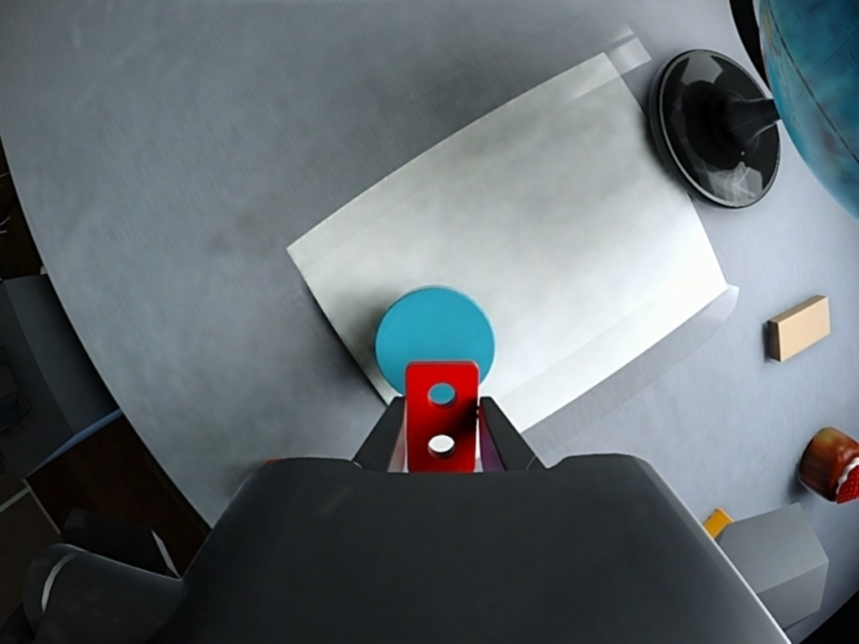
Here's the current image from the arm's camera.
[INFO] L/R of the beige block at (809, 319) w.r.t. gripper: Right.
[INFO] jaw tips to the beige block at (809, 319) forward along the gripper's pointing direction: 6 cm.
